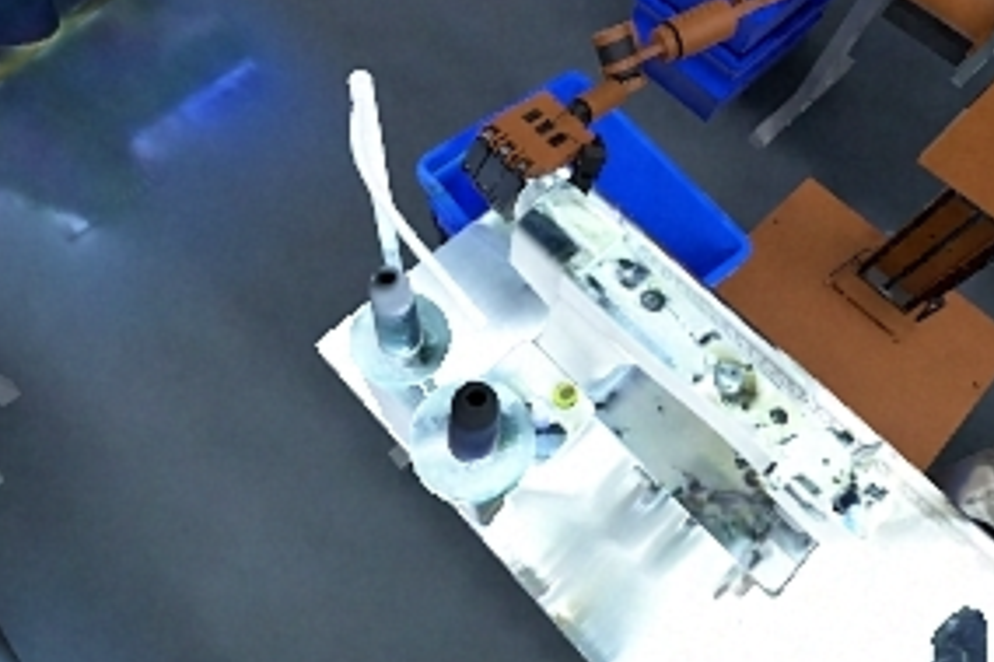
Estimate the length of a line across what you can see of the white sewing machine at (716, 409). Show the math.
Physical span ≈ 54.0 cm
Edge pixels: (522, 214), (849, 542)
Span in pixels = √((849 − 522)² + (542 − 214)²) = 463 px
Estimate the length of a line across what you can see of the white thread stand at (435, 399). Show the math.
Physical span ≈ 24.9 cm
Edge pixels: (360, 311), (514, 490)
Span in pixels = √((514 − 360)² + (490 − 311)²) = 236 px
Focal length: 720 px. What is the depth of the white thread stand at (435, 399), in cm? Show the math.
Distance from the camera = focal length × physical span / span in pixels = 720 × 24.9 / 236 = 76.0 cm
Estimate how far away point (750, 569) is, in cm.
96.9
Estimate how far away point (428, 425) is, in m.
0.730
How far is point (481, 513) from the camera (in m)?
0.924
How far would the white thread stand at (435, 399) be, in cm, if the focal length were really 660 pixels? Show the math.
Distance from the camera = focal length × physical span / span in pixels = 660 × 24.9 / 236 = 69.6 cm
